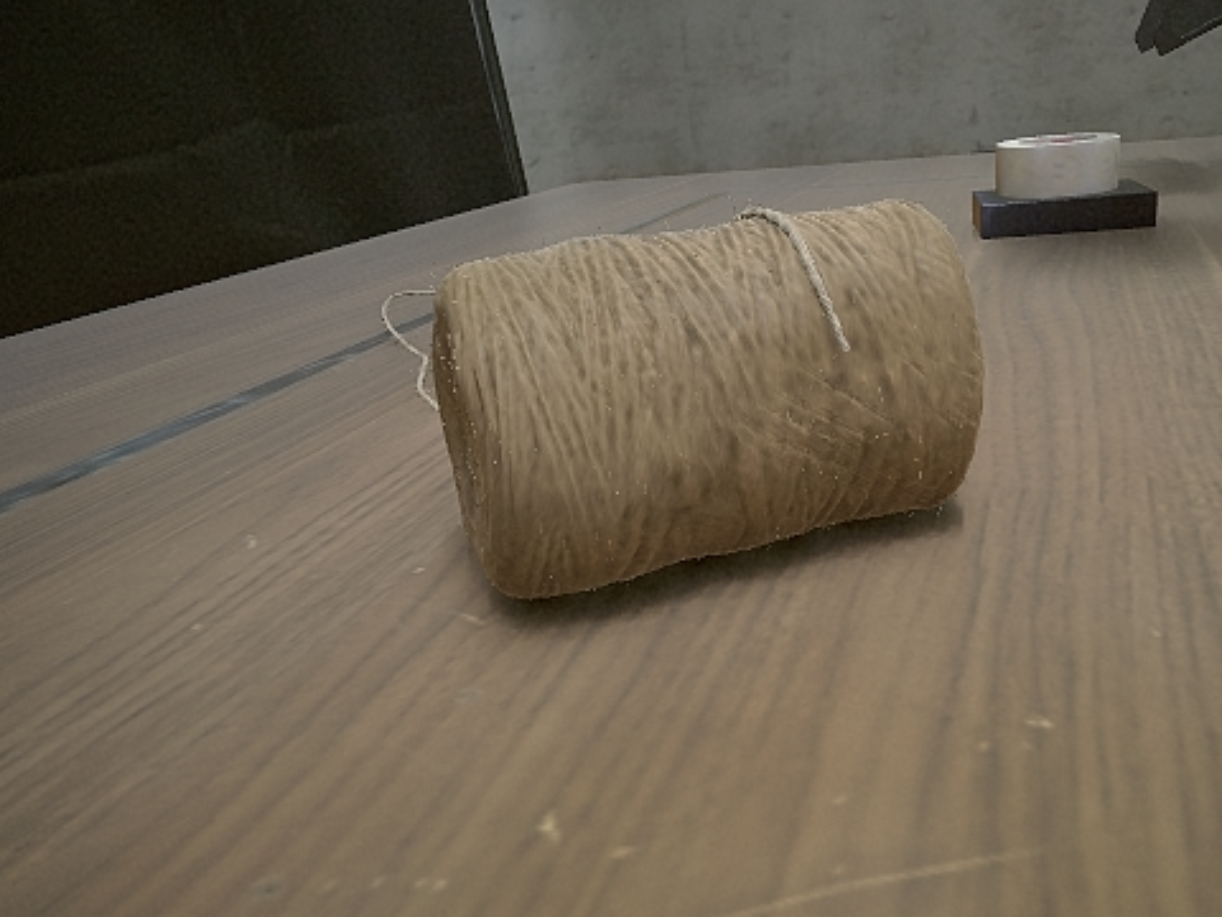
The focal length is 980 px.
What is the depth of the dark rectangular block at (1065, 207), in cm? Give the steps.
Actual size ≈ 9.7 cm
Edges: (972, 215), (1157, 201)
Size in the image = √((1157 - 972)² + (215 - 201)²) = 186 px
Depth = focal length · actual size / size in the image = 980 · 9.7 / 186 = 51.1 cm
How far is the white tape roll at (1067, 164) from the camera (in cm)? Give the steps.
Actual size ≈ 6.4 cm
Edges: (995, 165), (1116, 165)
Size in the image = 1116 - 995 = 121 px
Depth = focal length · actual size / size in the image = 980 · 6.4 / 121 = 51.8 cm
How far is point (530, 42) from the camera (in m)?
1.14
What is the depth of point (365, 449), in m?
0.30
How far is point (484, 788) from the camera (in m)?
0.15
